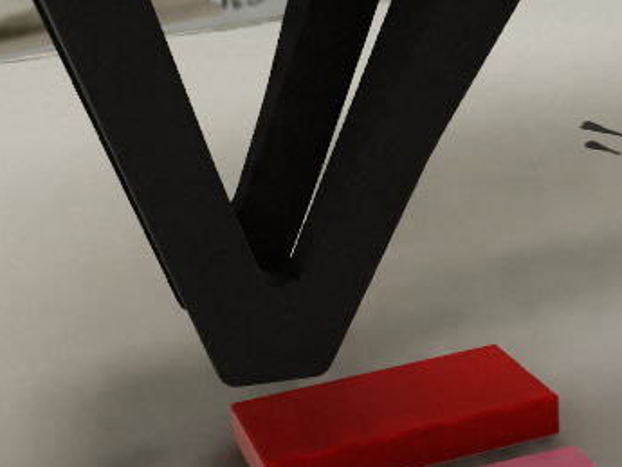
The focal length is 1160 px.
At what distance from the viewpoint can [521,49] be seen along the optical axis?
44.8 centimetres

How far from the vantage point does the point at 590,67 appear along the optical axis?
1.333 ft

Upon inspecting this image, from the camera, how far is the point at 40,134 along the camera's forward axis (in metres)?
0.394

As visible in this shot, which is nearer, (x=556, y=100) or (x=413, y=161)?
(x=413, y=161)

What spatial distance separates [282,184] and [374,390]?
34mm

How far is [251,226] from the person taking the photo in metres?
0.173

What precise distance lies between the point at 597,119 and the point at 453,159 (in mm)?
52

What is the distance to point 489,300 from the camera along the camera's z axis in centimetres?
22.2

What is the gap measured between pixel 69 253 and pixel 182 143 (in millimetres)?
149

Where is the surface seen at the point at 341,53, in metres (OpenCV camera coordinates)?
(0.004, -0.027, 0.171)

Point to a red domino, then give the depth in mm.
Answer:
(388, 424), 165 mm

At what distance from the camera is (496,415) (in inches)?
6.56

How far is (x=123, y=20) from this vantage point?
118mm

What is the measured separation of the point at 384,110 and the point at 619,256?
0.383 ft

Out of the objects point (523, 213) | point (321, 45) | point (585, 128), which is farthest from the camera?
point (585, 128)

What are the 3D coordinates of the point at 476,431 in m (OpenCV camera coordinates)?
(0.024, 0.028, 0.166)

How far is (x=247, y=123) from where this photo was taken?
1.241 ft

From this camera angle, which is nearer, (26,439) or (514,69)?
(26,439)
